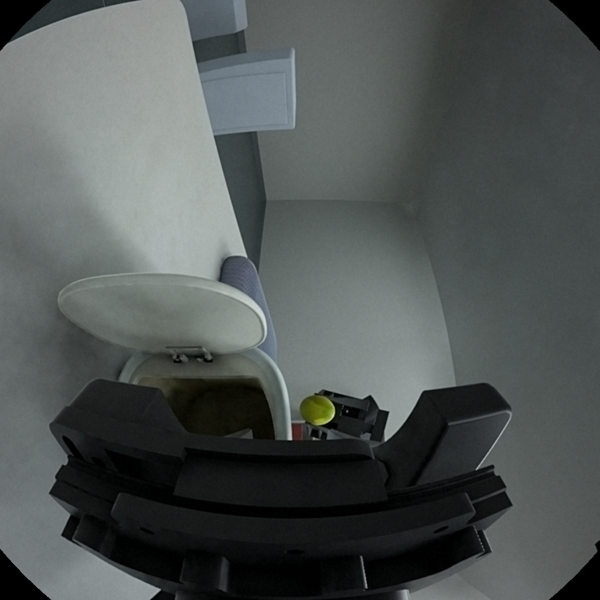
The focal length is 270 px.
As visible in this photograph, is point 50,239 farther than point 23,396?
Yes

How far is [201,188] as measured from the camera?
33.3cm

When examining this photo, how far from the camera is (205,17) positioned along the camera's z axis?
2.673 feet

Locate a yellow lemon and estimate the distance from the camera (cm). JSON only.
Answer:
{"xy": [319, 408], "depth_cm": 42.8}

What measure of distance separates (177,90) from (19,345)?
29.5 cm

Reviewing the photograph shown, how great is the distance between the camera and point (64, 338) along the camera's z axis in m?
0.115

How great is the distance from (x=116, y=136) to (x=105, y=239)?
8.2cm

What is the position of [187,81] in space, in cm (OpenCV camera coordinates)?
(-13.9, -27.0, 23.4)

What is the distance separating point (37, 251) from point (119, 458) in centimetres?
13.3

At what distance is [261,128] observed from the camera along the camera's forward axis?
1062mm

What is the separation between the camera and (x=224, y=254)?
0.458 meters

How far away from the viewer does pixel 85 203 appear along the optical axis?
0.127 metres

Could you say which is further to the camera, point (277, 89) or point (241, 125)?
point (241, 125)

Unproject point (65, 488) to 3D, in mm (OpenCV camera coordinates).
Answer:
(-40, 32, 25)

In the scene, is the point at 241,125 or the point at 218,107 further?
the point at 241,125

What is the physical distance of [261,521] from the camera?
24mm

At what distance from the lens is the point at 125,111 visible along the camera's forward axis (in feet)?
0.476

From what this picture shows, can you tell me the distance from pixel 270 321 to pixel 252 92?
3.206 feet
